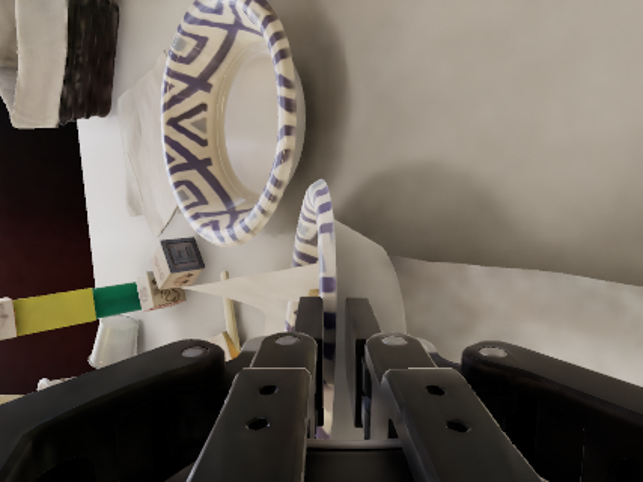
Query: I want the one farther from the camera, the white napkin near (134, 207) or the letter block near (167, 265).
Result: white napkin
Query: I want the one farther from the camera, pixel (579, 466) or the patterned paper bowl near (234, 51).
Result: patterned paper bowl near (234, 51)
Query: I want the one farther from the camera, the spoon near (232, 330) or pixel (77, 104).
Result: pixel (77, 104)
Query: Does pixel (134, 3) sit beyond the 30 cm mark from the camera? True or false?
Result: true
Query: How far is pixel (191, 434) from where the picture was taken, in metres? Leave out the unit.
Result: 0.088
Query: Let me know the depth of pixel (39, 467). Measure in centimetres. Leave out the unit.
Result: 6.3
